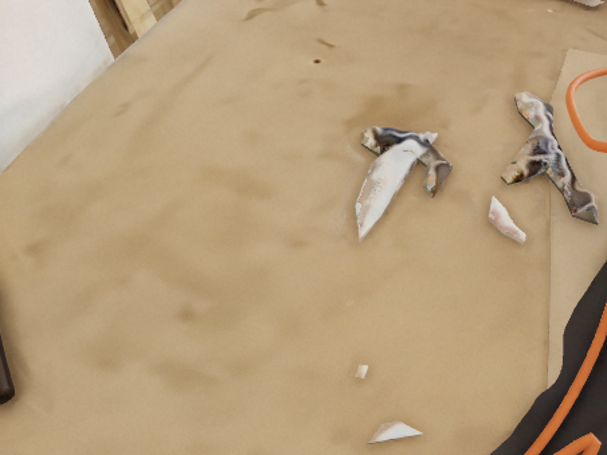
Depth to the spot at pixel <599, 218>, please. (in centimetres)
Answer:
46.0 cm
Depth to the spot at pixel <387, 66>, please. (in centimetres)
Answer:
60.2 cm
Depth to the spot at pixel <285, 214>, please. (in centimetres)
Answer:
51.7 cm
